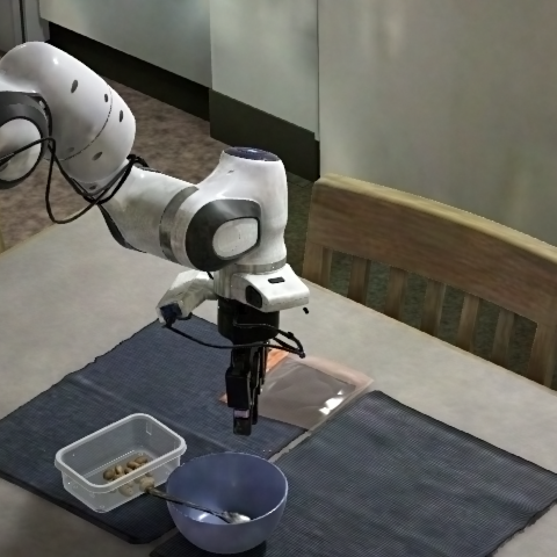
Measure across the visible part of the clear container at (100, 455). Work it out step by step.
Actual size ≈ 15.9 cm
Edges: (65, 489), (176, 434)
Size in the image = sqrt((176 - 65)^2 + (489 - 434)^2) = 124 px
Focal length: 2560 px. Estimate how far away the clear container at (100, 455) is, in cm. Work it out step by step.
Distance = focal length * actual size / size in the image = 2560 * 15.9 / 124 = 328.3 cm
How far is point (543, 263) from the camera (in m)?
3.475
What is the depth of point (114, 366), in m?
3.499
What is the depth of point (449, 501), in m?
3.211
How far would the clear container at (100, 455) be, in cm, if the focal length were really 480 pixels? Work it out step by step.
Distance = focal length * actual size / size in the image = 480 * 15.9 / 124 = 61.5 cm
